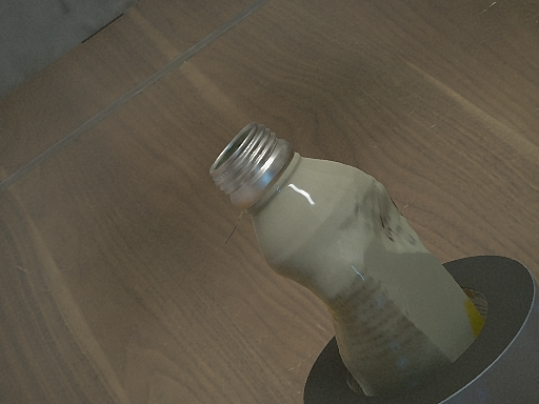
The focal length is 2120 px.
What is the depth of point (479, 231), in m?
1.189
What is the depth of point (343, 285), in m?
0.967
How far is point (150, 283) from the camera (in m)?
1.391
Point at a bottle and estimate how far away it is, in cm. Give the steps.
Position in the image: (376, 290)
Endpoints: (298, 283), (397, 207)
Size in the image = sqrt((397 - 298)^2 + (283 - 207)^2) = 125 px
Real size ≈ 6.2 cm
Depth = focal length * real size / size in the image = 2120 * 6.2 / 125 = 105.2 cm
